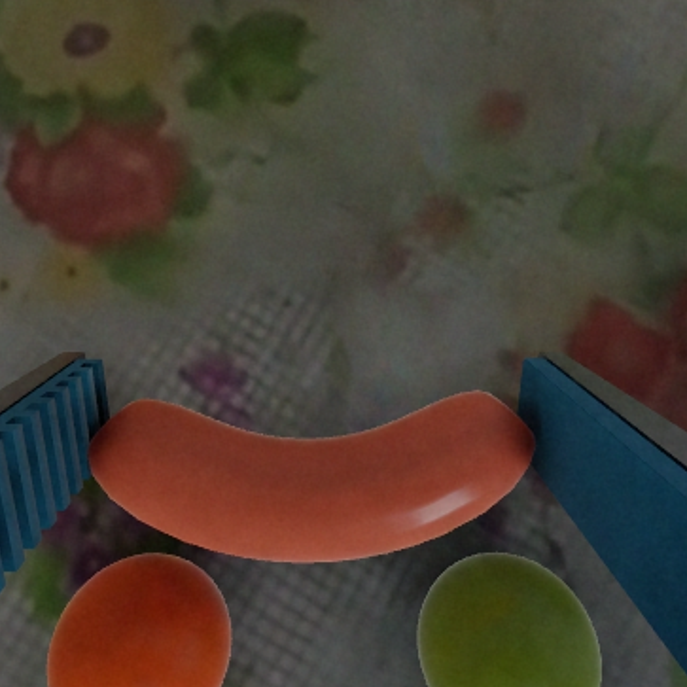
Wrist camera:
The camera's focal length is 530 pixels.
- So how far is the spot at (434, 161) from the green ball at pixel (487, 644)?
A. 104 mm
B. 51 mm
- A
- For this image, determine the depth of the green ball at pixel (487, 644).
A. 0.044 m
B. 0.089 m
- B
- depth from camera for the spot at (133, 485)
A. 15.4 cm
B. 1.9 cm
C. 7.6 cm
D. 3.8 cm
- C
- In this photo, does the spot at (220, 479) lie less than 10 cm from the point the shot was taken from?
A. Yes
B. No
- A
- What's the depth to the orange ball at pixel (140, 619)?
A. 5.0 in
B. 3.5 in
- B
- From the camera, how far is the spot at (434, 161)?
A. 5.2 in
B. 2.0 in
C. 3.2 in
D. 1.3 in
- A
